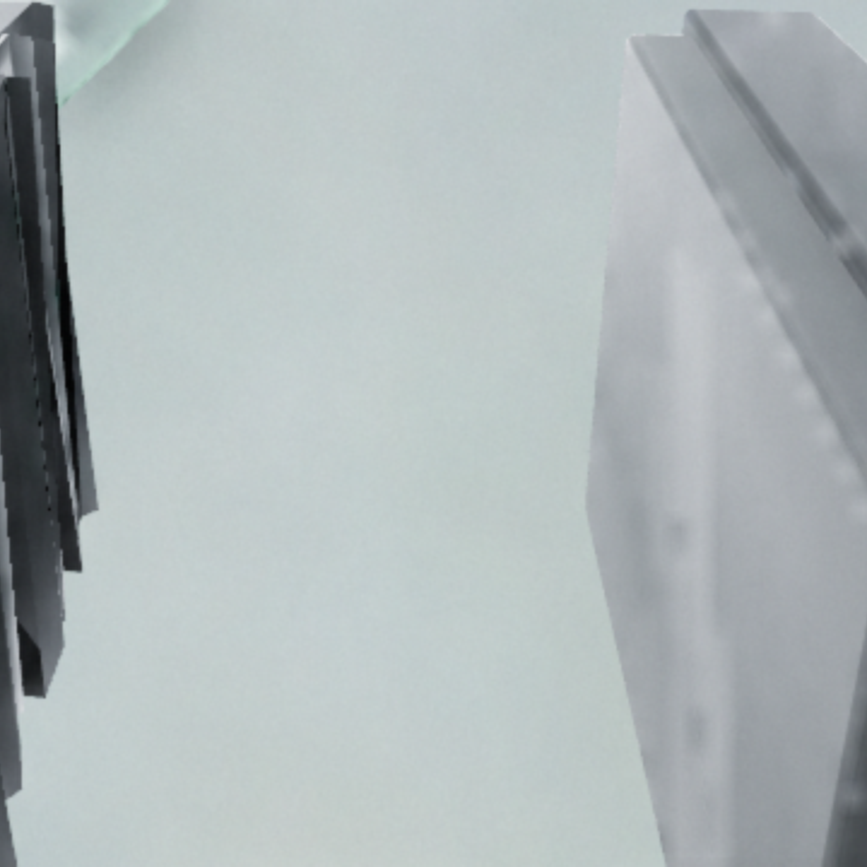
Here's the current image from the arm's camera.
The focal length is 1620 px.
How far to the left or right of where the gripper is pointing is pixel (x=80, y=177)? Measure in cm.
3.6cm left
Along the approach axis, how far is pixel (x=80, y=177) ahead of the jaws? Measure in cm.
12.0cm
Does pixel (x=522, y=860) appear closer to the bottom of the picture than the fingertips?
yes
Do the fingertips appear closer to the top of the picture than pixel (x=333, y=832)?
yes
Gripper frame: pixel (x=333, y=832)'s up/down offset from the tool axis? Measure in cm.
10.6cm down
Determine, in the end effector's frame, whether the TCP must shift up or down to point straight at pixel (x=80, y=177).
down
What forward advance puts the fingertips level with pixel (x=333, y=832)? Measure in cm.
7.6cm
